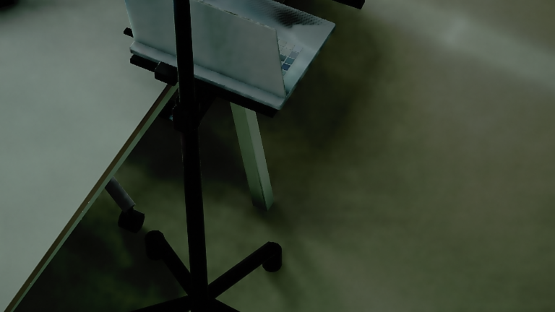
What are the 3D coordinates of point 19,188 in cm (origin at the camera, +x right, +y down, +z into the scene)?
(-52.8, 6.6, 443.5)

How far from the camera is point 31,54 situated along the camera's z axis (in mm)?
4640

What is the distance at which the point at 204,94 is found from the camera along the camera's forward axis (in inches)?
174.15

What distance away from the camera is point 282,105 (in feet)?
14.35

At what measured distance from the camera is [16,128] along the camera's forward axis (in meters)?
4.53

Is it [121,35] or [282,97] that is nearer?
[282,97]

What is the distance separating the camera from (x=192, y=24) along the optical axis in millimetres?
4309

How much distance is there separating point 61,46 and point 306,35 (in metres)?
0.55

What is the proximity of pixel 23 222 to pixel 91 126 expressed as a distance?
0.895 ft

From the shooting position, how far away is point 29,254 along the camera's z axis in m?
4.34

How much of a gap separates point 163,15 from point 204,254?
685mm

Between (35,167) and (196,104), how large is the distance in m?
0.37

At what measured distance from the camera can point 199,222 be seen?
469.1 cm

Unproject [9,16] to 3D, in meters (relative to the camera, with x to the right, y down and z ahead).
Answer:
(-0.582, -0.302, 4.702)

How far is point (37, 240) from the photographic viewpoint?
4.36 metres

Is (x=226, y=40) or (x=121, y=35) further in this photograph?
(x=121, y=35)

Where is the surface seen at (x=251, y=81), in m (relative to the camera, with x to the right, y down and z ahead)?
(-0.052, -0.150, 4.387)

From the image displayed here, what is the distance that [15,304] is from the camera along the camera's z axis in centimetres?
434.1

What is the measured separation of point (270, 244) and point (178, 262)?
0.737ft

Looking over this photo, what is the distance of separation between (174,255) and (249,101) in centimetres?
79.0
